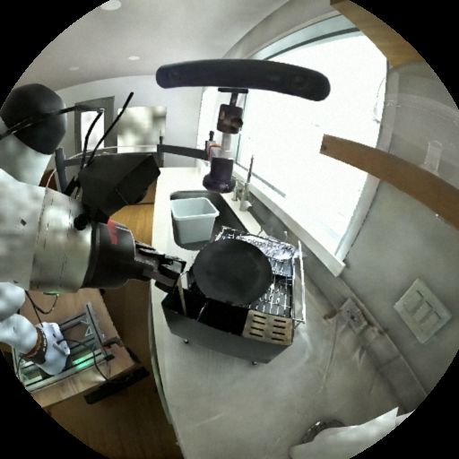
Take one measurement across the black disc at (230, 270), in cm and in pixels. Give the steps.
Actual span ≈ 22.7 cm
Edge pixels: (194, 260), (271, 282)
Span in the image = √((271 − 194)² + (282 − 260)²) = 80 px
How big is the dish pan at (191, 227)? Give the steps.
Actual span ≈ 26.7 cm
Edge pixels: (174, 222), (216, 216)
Span in the image = √((216 − 174)² + (222 − 216)²) = 42 px
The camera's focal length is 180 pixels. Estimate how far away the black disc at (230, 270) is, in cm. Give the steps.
Distance from the camera = focal length × actual span / span in the image = 180 × 22.7 / 80 = 51.1 cm
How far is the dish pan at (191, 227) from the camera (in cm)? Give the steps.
Distance from the camera = focal length × actual span / span in the image = 180 × 26.7 / 42 = 114.4 cm
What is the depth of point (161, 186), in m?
1.400
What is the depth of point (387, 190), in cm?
37.4
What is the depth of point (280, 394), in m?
0.305
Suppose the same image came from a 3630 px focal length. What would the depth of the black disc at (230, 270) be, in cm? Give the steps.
Distance from the camera = focal length × actual span / span in the image = 3630 × 22.7 / 80 = 1030.0 cm
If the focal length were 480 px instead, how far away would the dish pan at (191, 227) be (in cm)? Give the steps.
Distance from the camera = focal length × actual span / span in the image = 480 × 26.7 / 42 = 305.1 cm
